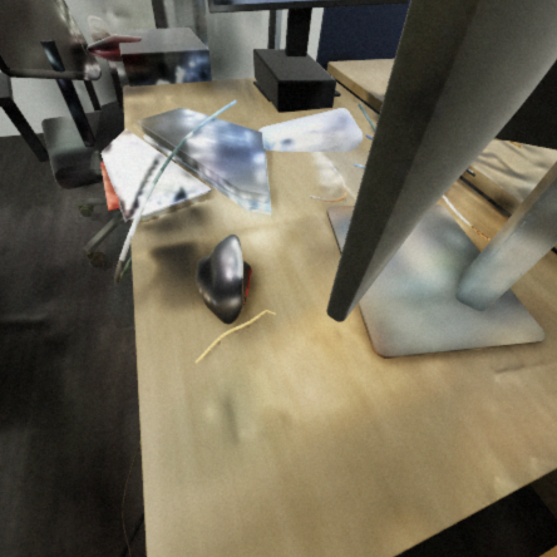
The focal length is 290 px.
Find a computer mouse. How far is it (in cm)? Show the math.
Location: (217, 294)
Opposite edges: (212, 251), (240, 313)
Span in pixels = √((240 − 212)² + (313 − 251)²) = 68 px
Actual span ≈ 8.0 cm
Distance from the camera = focal length × actual span / span in pixels = 290 × 8.0 / 68 = 34.1 cm
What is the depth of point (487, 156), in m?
0.559
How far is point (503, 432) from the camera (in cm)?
26.8
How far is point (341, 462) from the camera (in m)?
0.247
